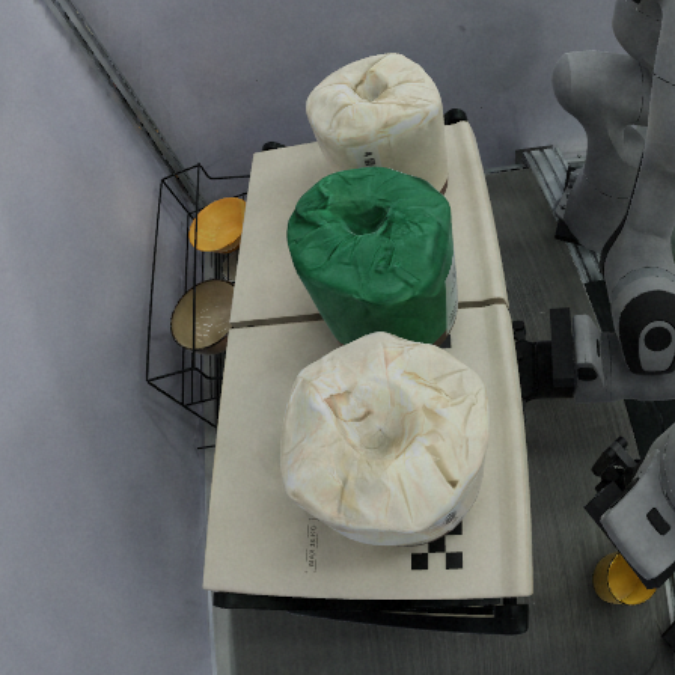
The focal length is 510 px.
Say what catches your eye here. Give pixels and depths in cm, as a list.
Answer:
- green paper roll (353, 265): 32.2 cm
- cream paper roll (397, 446): 27.2 cm

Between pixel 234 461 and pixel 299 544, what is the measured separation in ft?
0.287

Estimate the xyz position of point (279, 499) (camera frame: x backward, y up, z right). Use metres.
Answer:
(-0.379, -0.125, -0.044)

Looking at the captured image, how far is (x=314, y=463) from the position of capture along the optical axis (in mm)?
255

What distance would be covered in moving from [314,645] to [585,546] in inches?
17.75

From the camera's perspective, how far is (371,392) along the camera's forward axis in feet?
0.908

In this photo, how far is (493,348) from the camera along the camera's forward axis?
0.396 m

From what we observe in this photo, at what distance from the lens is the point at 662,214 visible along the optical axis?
0.509 meters

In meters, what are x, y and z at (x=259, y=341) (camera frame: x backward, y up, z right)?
(-0.447, -0.003, -0.068)

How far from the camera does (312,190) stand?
360mm

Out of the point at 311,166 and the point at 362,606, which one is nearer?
the point at 362,606

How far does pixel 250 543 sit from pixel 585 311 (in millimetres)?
743

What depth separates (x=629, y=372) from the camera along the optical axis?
21.25 inches

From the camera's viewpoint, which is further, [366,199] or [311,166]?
[311,166]

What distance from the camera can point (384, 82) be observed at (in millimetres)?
403

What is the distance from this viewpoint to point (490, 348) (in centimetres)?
39.7

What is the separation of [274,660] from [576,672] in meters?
0.475

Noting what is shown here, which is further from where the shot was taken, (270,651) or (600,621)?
(270,651)
